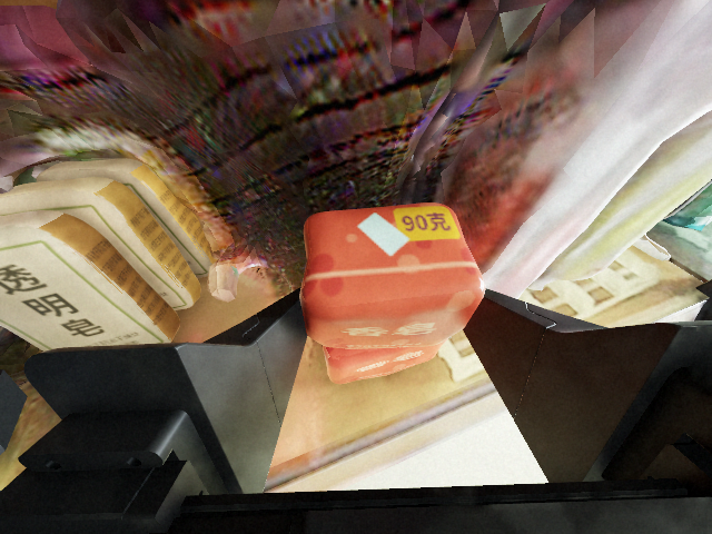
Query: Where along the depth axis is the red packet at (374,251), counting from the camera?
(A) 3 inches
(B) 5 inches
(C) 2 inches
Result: (A)
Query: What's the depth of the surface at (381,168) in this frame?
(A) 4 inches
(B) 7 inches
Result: (A)
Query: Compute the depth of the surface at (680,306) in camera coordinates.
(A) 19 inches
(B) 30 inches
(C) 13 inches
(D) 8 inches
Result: (D)
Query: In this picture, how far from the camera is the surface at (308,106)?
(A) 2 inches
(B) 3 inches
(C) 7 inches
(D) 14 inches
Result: (B)
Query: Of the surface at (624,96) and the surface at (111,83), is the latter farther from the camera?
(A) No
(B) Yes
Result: (B)
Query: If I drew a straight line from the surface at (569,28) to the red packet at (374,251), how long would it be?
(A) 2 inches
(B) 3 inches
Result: (B)
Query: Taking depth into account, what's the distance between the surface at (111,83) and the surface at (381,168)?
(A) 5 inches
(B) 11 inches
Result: (A)
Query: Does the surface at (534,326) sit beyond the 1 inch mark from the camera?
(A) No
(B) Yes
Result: (B)
